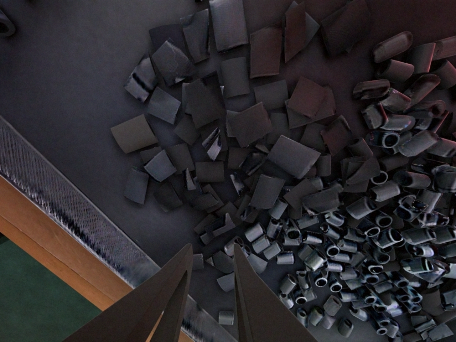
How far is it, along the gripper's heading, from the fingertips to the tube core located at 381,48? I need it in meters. 0.059 m forward.
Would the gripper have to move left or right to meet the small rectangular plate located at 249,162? Confirmed: right.
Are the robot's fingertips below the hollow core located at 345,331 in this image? No.
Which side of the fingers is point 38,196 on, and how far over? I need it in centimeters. Close to 15.5 cm to the left.
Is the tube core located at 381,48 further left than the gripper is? No.
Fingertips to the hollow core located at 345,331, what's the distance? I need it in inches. 9.6 in away.
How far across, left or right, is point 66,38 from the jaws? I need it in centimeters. 11.5 cm to the left, approximately.
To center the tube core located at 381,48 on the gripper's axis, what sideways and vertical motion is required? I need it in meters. Move the gripper 0.126 m to the right and 0.134 m up.
